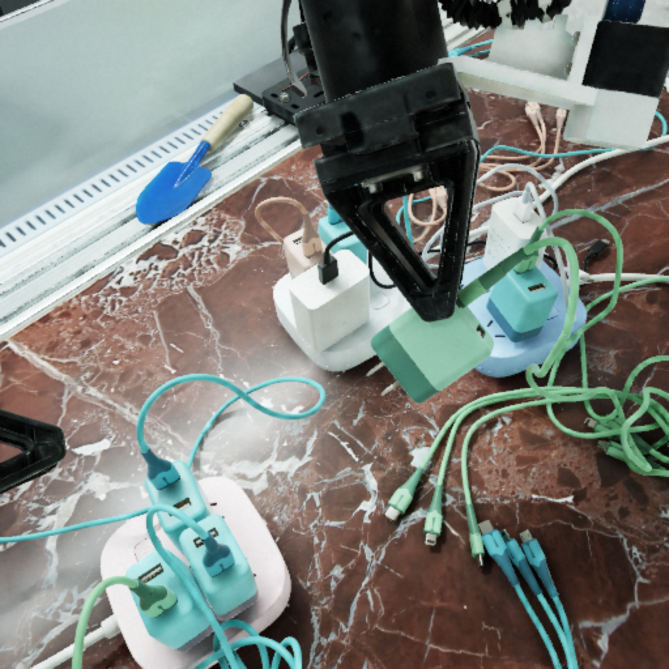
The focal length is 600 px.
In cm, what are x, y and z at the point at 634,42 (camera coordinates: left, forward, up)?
(-11.6, 23.2, 11.3)

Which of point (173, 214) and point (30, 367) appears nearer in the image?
point (30, 367)

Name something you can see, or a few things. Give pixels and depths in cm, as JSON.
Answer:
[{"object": "green plug", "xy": [421, 370], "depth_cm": 29.1}, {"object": "teal cable", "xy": [141, 418], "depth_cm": 29.8}, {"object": "white plug", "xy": [339, 277], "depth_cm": 41.7}, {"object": "blue trowel", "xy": [179, 196], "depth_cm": 61.4}, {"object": "teal plug", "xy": [230, 574], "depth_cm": 30.7}]

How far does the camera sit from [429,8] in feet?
0.822

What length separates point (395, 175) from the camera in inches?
9.81

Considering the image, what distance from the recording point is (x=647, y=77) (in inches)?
9.21

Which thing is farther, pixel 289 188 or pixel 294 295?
pixel 289 188

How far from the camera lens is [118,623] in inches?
13.47

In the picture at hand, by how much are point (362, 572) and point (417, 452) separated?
0.092 m

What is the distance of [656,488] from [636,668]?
11.5 cm

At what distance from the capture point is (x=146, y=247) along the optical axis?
0.579 meters

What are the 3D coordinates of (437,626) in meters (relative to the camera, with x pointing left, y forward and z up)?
(-0.061, 0.357, -0.174)

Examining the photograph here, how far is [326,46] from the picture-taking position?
25.7cm

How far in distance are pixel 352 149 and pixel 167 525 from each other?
8.69 inches

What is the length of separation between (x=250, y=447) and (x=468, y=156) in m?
0.276

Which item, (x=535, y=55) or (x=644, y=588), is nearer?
(x=535, y=55)

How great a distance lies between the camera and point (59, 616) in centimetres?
37.5

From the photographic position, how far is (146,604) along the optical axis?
28.3cm
